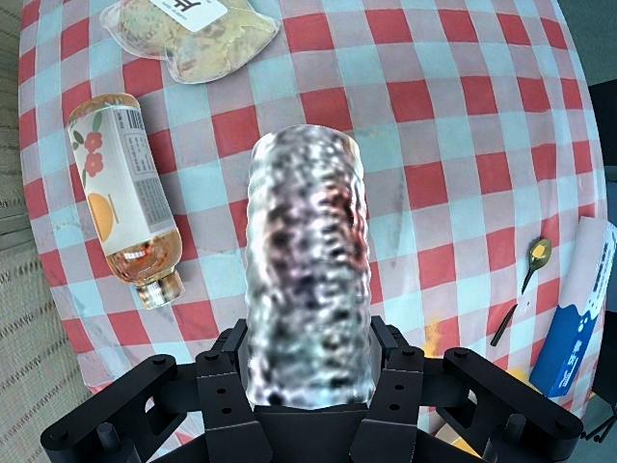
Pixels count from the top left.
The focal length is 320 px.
**How much should the hand move in the plane perpendicular to the gripper's axis to point right at the toothpaste box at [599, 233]? Round it. Answer in a sentence.**
In its own frame, the gripper should go toward the toothpaste box by 33 centimeters right and 4 centimeters up.

**How much should the hand move in the plane perpendicular to the gripper's axis to point right at the black spoon at [545, 249]? Round it. Answer in a sentence.**
In its own frame, the gripper should go toward the black spoon at [545, 249] by 26 centimeters right and 2 centimeters up.

**How much should the hand move in the plane perpendicular to the gripper's axis to point right at the drink bottle at [146, 210]? Round it. Answer in a sentence.**
In its own frame, the gripper should go toward the drink bottle at [146, 210] by 12 centimeters left and 6 centimeters up.

**Along the approach direction, how far must the gripper still advance to reach the drink bottle at [146, 210]? Round it. Answer in a sentence.**
The axial distance from the jaws to the drink bottle at [146, 210] is 7 centimeters.

**In the approach direction, what's the distance between the fingertips and the toothpaste box? Round it. Answer in a sentence.**
The fingertips would come level with the toothpaste box after a forward move of 12 centimeters.

**if the hand moves 30 centimeters straight ahead, does it still fall short of the black spoon at [545, 249]
(yes/no)**
no

